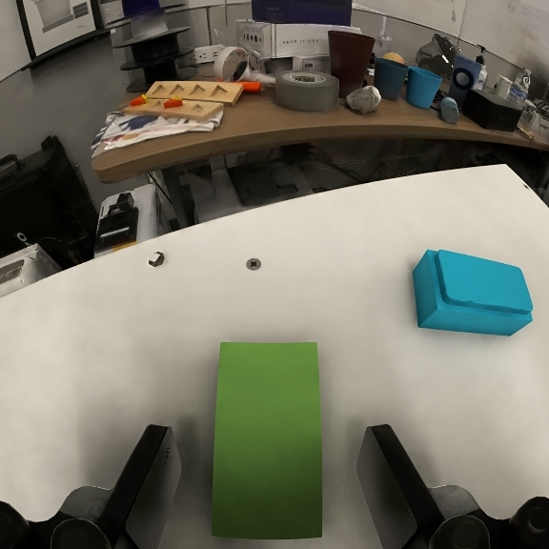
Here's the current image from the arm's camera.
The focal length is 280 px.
> The blue toy brick near <499, 305>: does the gripper go up or down in its camera picture to point straight at it?
up
> If the gripper were to line up with the point at <484, 420>, would it shift left or right?
right
> Calculate the tool-frame translation, excluding approach, that aligns the gripper with the point at <338, 298>. [cm] No need to be exact.
right by 3, up by 3
> Estimate the camera's range to the blue toy brick near <499, 305>. [cm] No need to be exact. Leave out the unit.
9
> What horizontal-and-vertical displacement aligns the gripper with the point at <239, 336>? [cm] No need to be exact.
left by 1, up by 2
